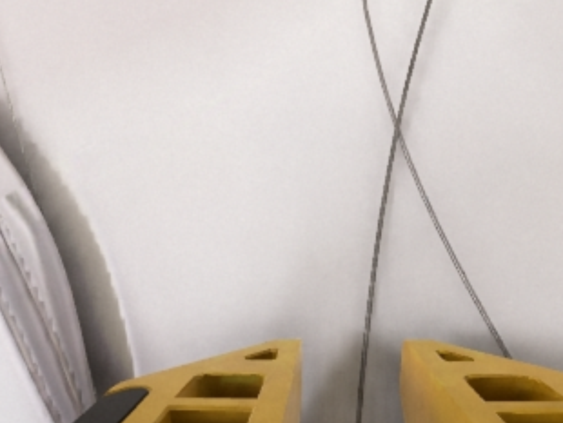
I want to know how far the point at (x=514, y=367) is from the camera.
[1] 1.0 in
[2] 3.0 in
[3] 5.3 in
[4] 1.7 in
2
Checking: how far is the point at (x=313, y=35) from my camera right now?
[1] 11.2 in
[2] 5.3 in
2
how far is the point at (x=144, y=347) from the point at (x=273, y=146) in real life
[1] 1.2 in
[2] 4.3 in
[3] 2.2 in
3
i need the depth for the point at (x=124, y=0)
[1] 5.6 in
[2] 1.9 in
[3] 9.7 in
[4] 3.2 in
1
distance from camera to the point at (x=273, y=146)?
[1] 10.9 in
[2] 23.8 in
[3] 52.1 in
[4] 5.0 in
4
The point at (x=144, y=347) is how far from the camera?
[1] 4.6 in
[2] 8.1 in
1
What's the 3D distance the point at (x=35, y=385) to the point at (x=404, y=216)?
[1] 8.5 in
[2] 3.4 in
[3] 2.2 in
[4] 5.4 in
2
